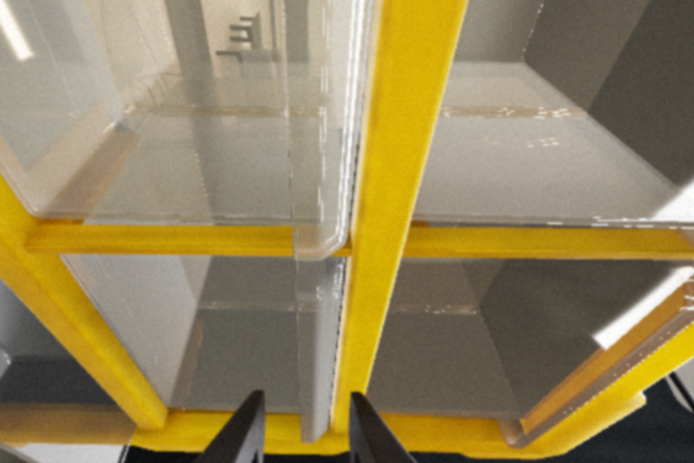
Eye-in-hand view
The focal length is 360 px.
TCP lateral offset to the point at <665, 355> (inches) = right: 4.3
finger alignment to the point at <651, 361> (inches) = right: 4.2; up: 0.2
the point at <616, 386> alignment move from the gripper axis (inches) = right: 4.2; down: 0.4
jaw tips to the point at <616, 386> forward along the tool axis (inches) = 0.8
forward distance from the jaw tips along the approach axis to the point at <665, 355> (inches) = 0.5
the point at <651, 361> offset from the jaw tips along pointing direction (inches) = 0.6
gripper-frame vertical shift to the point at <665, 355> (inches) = up: 0.4
